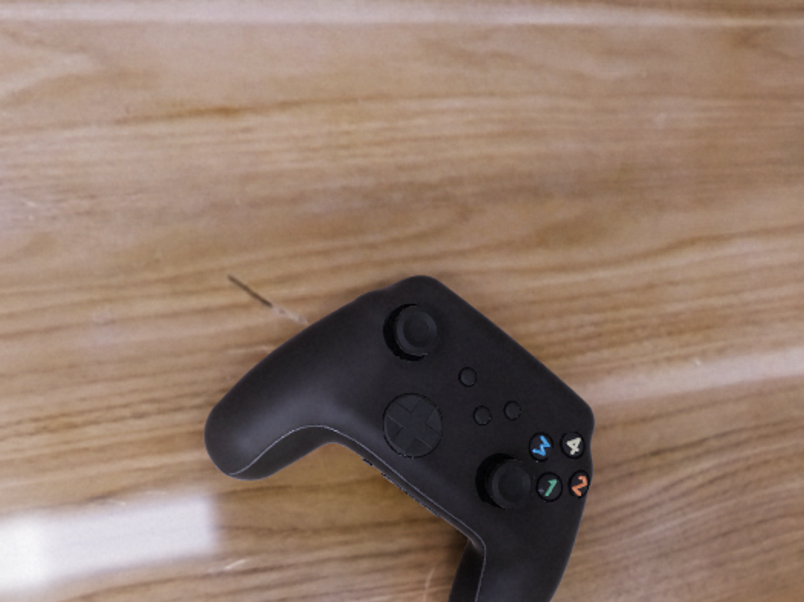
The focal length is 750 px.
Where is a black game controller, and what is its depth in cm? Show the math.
Pixel: (481, 430)
Edge pixels: (282, 342), (571, 549)
Size in pixels = √((571 − 282)² + (549 − 342)²) = 355 px
Physical size ≈ 13.7 cm
Depth = focal length × physical size ÷ size in pixels = 750 × 13.7 ÷ 355 = 28.9 cm
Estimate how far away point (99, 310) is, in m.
0.289
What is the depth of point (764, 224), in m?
0.372
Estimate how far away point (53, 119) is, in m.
0.287
